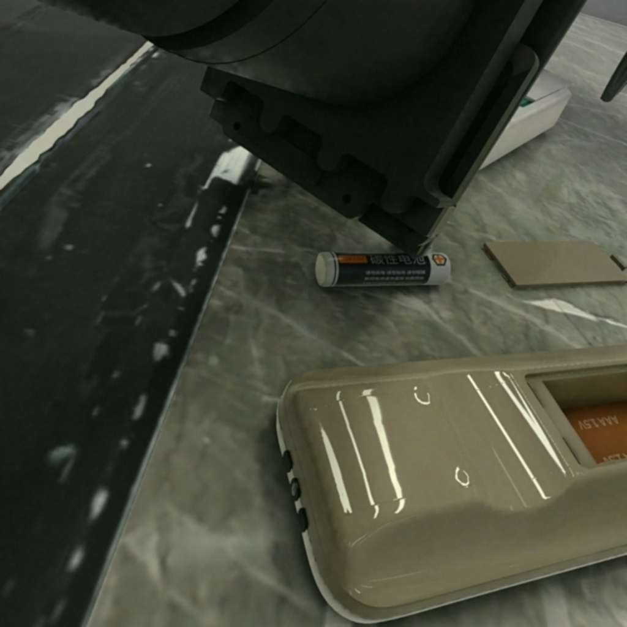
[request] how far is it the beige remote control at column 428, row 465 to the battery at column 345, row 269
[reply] approximately 71mm
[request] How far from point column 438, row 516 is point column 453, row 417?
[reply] approximately 23mm
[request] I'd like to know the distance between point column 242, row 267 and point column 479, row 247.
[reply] approximately 92mm
